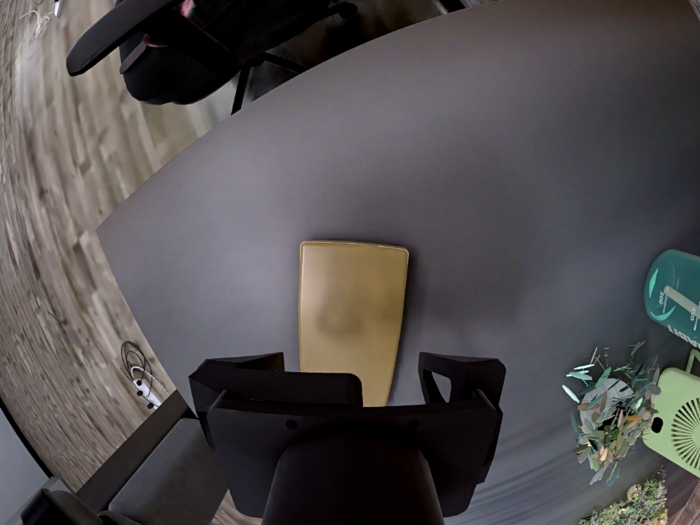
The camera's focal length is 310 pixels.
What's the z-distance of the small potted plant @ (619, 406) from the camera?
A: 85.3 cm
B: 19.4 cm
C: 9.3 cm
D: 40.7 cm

B

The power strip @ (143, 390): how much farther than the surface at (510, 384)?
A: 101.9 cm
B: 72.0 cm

A

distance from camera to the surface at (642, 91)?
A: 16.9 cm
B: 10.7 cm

A

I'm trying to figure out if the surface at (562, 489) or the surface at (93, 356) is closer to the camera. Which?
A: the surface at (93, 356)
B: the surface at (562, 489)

B

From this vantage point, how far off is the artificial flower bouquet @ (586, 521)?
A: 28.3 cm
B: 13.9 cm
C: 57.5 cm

A

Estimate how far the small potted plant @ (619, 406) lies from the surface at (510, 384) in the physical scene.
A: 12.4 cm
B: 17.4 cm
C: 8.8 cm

A

